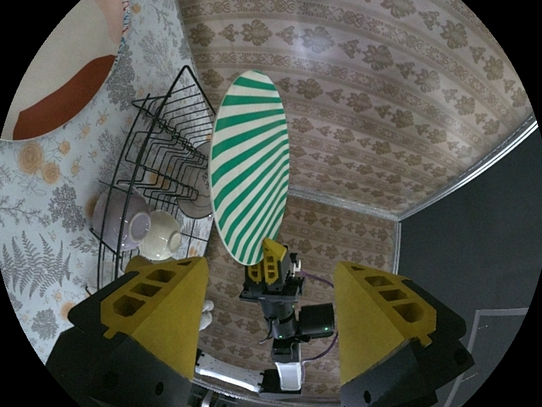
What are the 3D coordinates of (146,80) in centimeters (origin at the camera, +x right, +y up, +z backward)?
(-23.4, 23.1, -25.4)

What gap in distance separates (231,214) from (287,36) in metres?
0.393

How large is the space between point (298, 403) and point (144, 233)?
1.034 metres

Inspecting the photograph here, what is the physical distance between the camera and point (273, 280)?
10.07 inches

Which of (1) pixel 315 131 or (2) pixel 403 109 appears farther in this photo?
(1) pixel 315 131

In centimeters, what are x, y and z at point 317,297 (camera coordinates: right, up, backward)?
(21.0, -42.4, -78.3)

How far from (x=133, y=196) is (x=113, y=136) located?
0.371ft

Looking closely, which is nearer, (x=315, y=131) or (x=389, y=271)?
(x=315, y=131)

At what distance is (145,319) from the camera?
3.8 centimetres

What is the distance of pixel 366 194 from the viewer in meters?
0.816

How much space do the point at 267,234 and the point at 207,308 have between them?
22.66 inches

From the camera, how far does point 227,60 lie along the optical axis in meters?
0.383

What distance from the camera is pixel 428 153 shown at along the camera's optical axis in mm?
459

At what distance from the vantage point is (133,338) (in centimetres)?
3.1

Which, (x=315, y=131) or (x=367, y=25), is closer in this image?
(x=367, y=25)

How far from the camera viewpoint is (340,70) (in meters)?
0.347

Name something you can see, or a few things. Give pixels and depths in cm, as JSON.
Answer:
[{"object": "black wire dish rack", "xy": [143, 146], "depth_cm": 19.5}]

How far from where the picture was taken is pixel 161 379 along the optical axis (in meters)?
0.037
